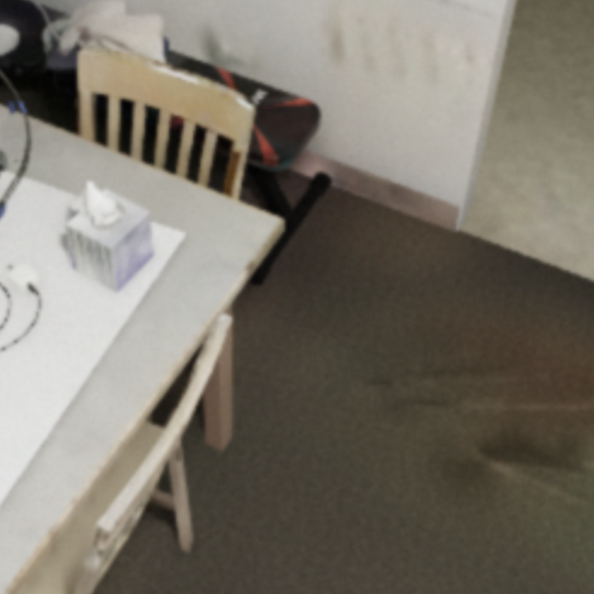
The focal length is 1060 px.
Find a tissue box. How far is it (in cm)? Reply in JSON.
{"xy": [126, 247], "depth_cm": 199.4}
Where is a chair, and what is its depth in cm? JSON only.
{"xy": [63, 583], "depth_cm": 193.3}
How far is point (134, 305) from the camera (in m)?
2.013
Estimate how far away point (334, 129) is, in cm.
321.8
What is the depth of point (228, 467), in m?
2.627
